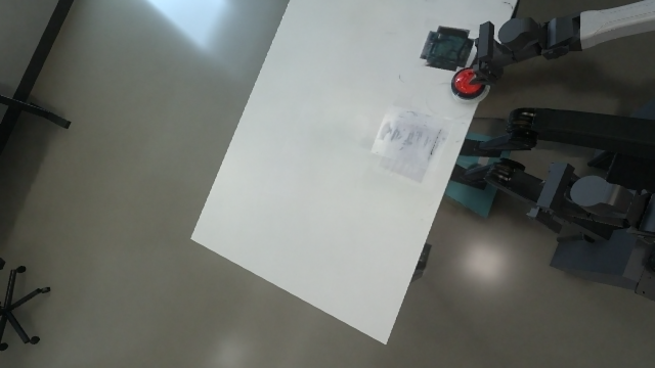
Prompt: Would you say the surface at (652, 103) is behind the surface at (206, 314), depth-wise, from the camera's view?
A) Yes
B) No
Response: B

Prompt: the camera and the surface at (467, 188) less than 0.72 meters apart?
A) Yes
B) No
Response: B

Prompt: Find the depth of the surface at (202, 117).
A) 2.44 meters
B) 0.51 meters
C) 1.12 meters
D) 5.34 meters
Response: A

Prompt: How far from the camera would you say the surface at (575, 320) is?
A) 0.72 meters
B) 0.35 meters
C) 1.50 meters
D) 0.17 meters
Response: C

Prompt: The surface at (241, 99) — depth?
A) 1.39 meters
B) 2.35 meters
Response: B

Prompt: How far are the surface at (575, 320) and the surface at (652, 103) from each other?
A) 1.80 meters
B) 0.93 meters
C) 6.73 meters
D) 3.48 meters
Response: B

